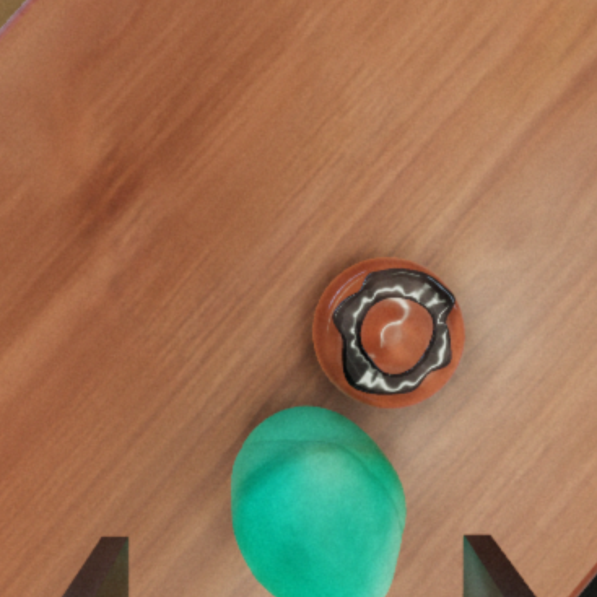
How far does the hand have to reach forward to get level with the green ball? (in millimetres) Digits only.
25
Would the brown round toy donut remain out ahead of the end effector after it moves 34 mm forward?
Yes
Need the left-right offset of the brown round toy donut wrt the fingertips. (in millimetres)
26 right
how far up or down should you move the gripper, in its own frame, to line up on the brown round toy donut? (in millimetres)
50 up
Tell me the gap between the fingertips and the spot at (509, 36). (in millimetres) Digits only.
221
Determine how far the end effector tips are from the spot at (85, 298). (in millimetres) Digits only.
138
